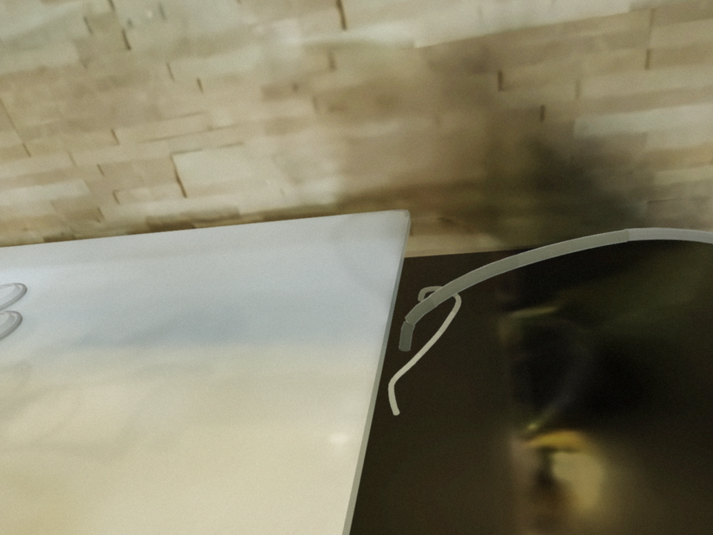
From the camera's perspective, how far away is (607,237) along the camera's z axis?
0.608 m

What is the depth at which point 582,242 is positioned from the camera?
60.2 cm

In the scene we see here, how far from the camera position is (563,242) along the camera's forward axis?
23.72 inches

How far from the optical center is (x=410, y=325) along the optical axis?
0.587 m

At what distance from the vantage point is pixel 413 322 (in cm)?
58.7

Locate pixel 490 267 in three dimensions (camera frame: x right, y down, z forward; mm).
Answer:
(159, 0, 587)

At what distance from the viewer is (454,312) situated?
576 mm

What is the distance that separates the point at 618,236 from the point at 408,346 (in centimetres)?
29.4

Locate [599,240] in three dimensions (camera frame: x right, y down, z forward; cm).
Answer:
(29.7, -3.3, 60.5)

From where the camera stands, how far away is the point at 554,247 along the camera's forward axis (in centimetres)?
59.7

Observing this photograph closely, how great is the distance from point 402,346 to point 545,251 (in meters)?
0.206

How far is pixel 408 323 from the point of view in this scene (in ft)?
1.932

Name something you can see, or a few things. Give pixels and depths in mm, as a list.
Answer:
- thin pale cable [392,400]: 503 mm
- grey cable [412,317]: 586 mm

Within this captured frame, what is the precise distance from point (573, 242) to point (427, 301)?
0.193 metres
